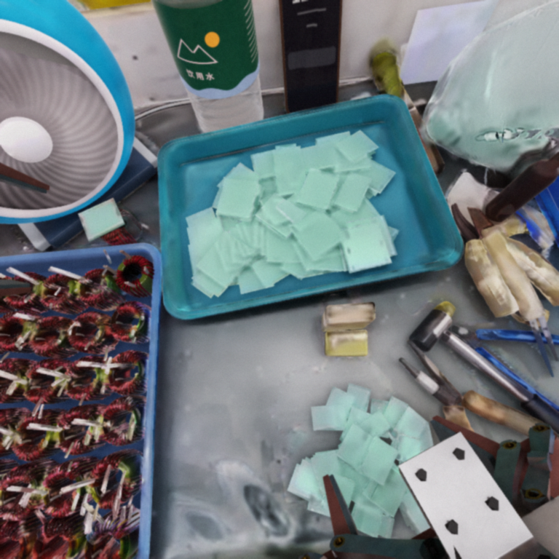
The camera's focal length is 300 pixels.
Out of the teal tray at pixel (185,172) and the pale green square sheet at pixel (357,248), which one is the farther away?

teal tray

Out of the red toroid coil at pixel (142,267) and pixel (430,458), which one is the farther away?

red toroid coil at pixel (142,267)

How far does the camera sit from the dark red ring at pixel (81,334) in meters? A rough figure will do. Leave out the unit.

0.33

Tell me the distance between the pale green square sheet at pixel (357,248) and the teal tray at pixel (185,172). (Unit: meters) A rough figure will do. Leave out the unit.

0.26

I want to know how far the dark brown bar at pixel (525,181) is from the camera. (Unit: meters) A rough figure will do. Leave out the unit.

0.31

